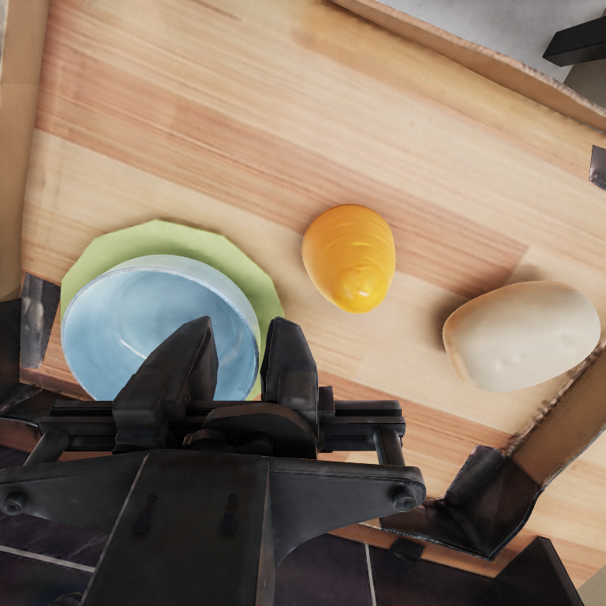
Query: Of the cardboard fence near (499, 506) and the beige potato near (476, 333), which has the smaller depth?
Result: the beige potato
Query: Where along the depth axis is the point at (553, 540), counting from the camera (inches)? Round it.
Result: 10in
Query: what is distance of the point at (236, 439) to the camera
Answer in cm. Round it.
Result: 10cm
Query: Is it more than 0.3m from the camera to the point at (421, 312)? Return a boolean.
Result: false
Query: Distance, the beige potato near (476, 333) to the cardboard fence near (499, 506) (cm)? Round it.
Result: 12cm
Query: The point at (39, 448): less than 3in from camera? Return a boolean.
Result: false
